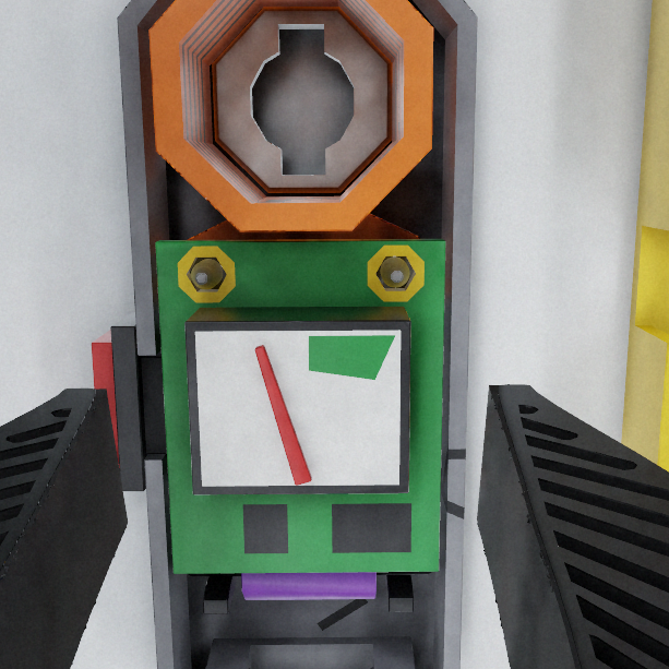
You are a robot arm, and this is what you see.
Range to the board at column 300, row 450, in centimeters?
16.0cm.

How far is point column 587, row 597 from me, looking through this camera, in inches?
3.2in.

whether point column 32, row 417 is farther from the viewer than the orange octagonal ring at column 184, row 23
No.

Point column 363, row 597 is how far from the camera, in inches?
7.7in.

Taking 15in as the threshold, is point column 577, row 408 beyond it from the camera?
No.

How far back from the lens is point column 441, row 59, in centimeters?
18.2cm.

